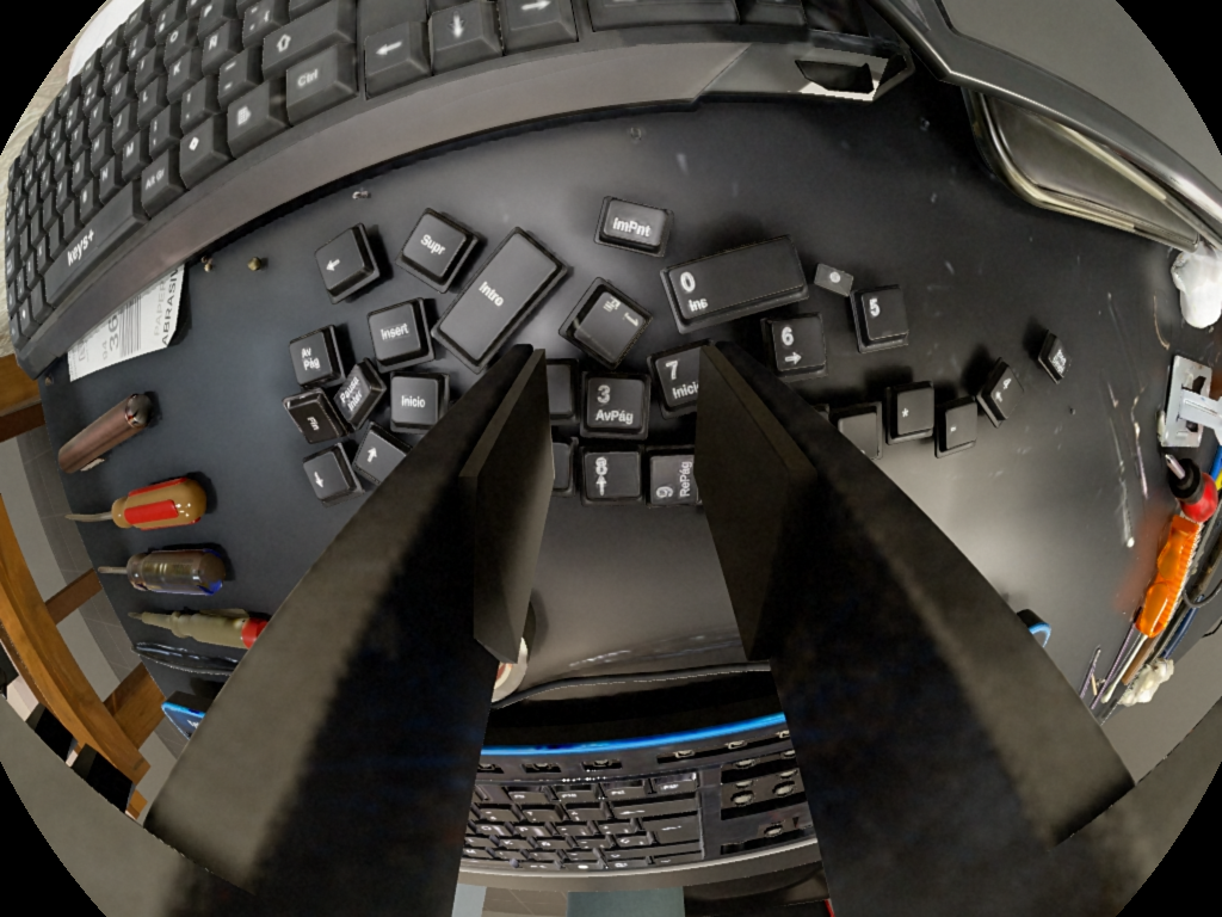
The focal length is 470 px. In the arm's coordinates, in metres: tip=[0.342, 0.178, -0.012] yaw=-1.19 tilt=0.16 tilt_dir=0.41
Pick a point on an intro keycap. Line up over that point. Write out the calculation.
Intro keycap: pixel (497, 320)
Where the gripper would land: (623, 393)
Gap right in the image: about -0.031 m
Gap up in the image: about 0.019 m
Image right, in the arm's axes = (cos(yaw), sin(yaw)) = (cos(-1.19), sin(-1.19)) = (0.372, -0.928)
Image up, in the arm's axes = (-sin(yaw), cos(yaw)) = (0.928, 0.372)
Move = gap right * image right + gap up * image up = -0.031 * (0.372, -0.928) + 0.019 * (0.928, 0.372) = (0.006, 0.036) m
Goal = tip + move = (0.342, 0.178) + (0.006, 0.036) = (0.348, 0.214) m
Length of the move = sqrt(0.006^2 + 0.036^2) = 0.036 m
Lined up before moving (within 0.02 m)? 0.036 >= 0.02, so no
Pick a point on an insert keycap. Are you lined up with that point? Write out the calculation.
Insert keycap: pixel (407, 344)
Where the gripper would land: (623, 393)
Gap right in the image: about -0.056 m
Gap up in the image: about 0.015 m
Image right, in the arm's axes = (cos(yaw), sin(yaw)) = (cos(-1.19), sin(-1.19)) = (0.372, -0.928)
Image up, in the arm's axes = (-sin(yaw), cos(yaw)) = (0.928, 0.372)
Move = gap right * image right + gap up * image up = -0.056 * (0.372, -0.928) + 0.015 * (0.928, 0.372) = (-0.007, 0.058) m
Goal = tip + move = (0.342, 0.178) + (-0.007, 0.058) = (0.335, 0.236) m
Length of the move = sqrt((-0.007)^2 + 0.058^2) = 0.058 m
Lined up (within 0.02 m)? 0.058 >= 0.02, so no
